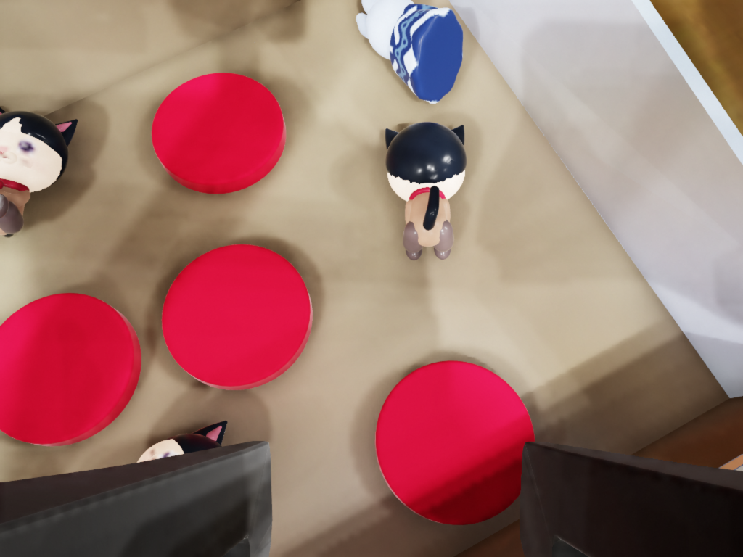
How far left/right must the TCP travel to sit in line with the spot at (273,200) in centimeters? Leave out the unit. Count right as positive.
-3.7

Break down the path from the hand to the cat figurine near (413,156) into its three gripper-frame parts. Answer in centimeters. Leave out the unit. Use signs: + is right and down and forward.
0.9, -4.9, 10.8

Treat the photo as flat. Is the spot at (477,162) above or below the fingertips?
above

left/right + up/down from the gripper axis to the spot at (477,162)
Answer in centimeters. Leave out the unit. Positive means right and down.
3.3, -4.8

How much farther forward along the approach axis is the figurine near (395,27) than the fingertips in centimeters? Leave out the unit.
13.6

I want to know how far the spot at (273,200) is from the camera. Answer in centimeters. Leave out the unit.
20.1

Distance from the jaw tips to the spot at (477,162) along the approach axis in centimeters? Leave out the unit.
13.2

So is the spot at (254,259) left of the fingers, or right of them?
left

